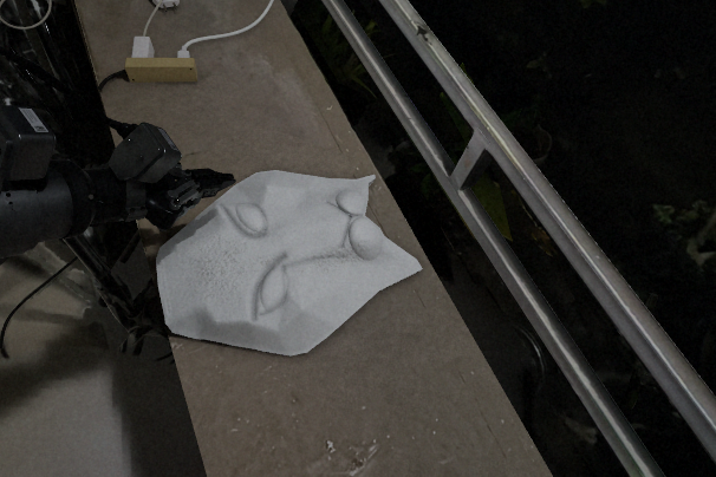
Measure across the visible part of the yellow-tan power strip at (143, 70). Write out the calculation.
Real size ≈ 13.8 cm
Edges: (113, 73), (196, 66)
Size in the image = √((196 − 113)² + (73 − 66)²) = 83 px
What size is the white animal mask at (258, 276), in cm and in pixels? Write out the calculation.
Real size ≈ 30.9 cm
Edges: (179, 334), (368, 198)
Size in the image = √((368 − 179)² + (334 − 198)²) = 233 px
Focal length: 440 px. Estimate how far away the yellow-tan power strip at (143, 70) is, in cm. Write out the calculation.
Distance = focal length × real size / size in the image = 440 × 13.8 / 83 = 73.2 cm
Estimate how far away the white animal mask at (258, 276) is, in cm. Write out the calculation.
Distance = focal length × real size / size in the image = 440 × 30.9 / 233 = 58.4 cm
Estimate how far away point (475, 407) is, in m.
0.591
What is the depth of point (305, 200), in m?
0.656
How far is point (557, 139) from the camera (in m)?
1.688
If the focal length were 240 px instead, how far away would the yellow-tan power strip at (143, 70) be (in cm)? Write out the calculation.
Distance = focal length × real size / size in the image = 240 × 13.8 / 83 = 39.9 cm
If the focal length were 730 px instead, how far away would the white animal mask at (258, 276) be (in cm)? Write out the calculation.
Distance = focal length × real size / size in the image = 730 × 30.9 / 233 = 96.8 cm
